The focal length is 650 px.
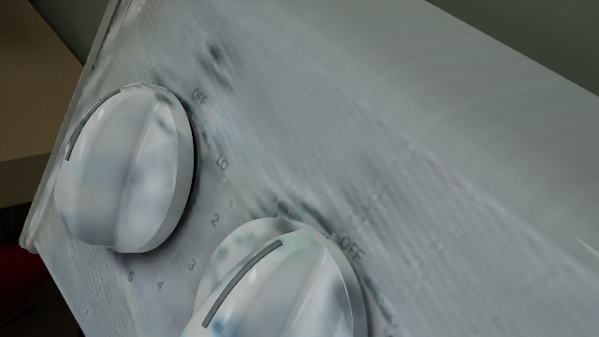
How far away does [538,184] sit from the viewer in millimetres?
126

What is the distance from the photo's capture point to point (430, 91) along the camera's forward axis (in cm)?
14.8

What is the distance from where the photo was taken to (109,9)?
0.746 ft

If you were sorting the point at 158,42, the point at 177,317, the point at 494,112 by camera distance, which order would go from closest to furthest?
the point at 494,112
the point at 177,317
the point at 158,42

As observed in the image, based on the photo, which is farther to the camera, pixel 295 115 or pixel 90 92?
pixel 90 92

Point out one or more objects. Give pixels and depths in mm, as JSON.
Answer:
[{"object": "stove knob", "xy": [122, 201], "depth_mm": 193}]

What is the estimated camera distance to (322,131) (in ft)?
0.523

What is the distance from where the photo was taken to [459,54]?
0.552 ft

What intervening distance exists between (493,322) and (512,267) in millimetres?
11

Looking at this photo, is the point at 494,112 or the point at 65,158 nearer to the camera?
the point at 494,112

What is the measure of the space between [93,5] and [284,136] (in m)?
0.528

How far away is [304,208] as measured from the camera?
0.161 meters

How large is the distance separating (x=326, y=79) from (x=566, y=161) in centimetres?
5.9

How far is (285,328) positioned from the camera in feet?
0.469

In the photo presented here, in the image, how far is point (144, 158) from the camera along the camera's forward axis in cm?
18.8

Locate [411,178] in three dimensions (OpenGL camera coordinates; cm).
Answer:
(2.4, -0.2, -14.1)

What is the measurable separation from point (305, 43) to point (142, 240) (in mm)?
74

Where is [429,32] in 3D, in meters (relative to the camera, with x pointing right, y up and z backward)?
(0.035, 0.037, -0.178)
